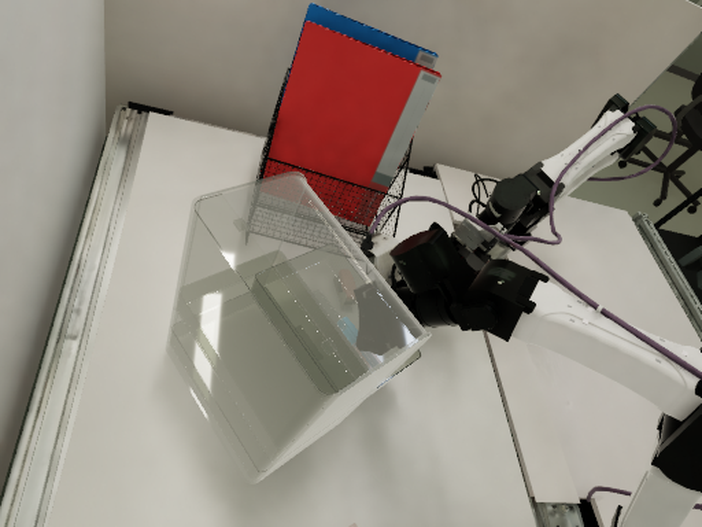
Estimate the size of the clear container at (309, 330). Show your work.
Real size ≈ 28.8 cm
Edge pixels: (187, 221), (345, 417)
Size in the image = √((345 − 187)² + (417 − 221)²) = 252 px
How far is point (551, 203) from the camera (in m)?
0.804
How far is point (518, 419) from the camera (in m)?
0.888
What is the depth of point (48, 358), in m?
0.683
